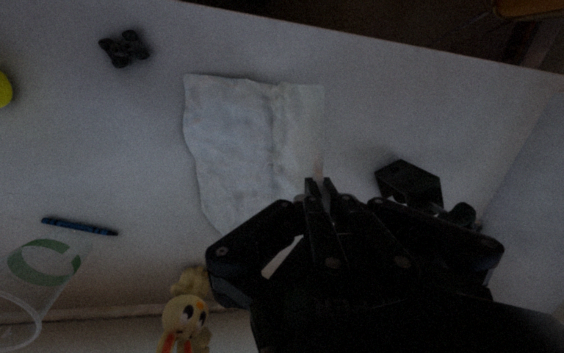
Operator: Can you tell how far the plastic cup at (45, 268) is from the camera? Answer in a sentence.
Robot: The z-distance from the camera to the plastic cup at (45, 268) is 22.2 cm.
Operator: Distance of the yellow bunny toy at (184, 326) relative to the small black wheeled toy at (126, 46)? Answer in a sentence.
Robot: The estimated distance from the yellow bunny toy at (184, 326) to the small black wheeled toy at (126, 46) is 32.5 cm.
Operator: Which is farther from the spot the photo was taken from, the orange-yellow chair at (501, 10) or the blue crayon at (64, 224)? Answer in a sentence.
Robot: Of the orange-yellow chair at (501, 10) and the blue crayon at (64, 224), the one with the larger depth is the orange-yellow chair.
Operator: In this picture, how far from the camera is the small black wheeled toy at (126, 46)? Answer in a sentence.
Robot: The small black wheeled toy at (126, 46) sits 20.1 cm from the camera.
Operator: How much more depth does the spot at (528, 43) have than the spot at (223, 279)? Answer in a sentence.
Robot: How much farther the spot at (528, 43) is than the spot at (223, 279) from the camera: 104.9 cm.
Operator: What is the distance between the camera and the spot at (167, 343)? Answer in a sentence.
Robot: In camera coordinates, the spot at (167, 343) has a depth of 23.8 cm.
